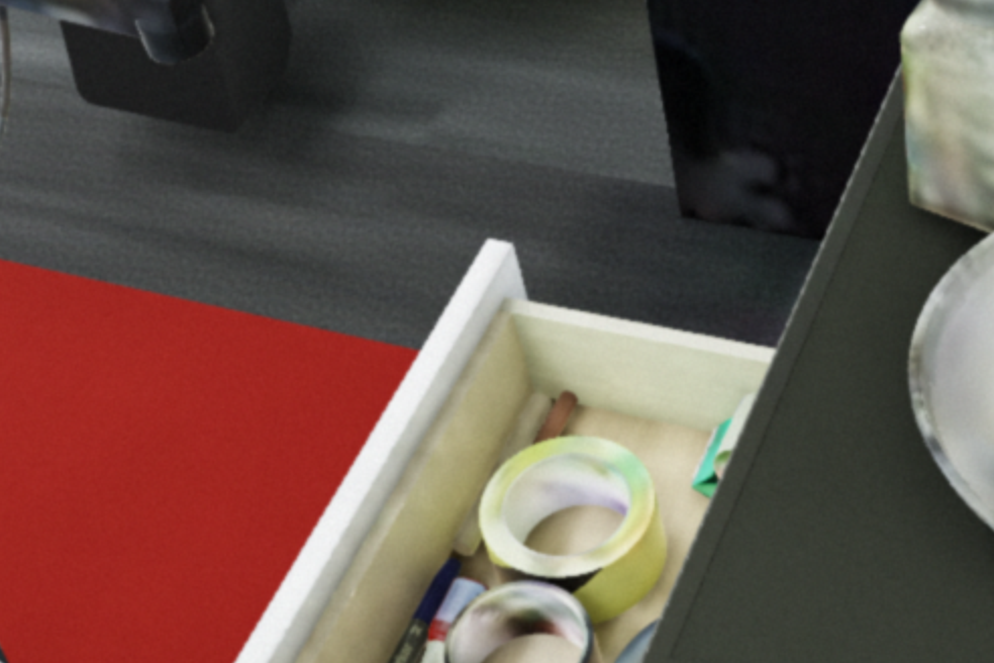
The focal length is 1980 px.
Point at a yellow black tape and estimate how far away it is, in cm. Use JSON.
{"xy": [609, 480], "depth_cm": 122.6}
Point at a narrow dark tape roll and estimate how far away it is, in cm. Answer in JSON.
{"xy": [530, 613], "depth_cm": 118.0}
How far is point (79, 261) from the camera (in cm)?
263.4
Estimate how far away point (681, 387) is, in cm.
125.6
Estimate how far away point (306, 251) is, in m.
2.560
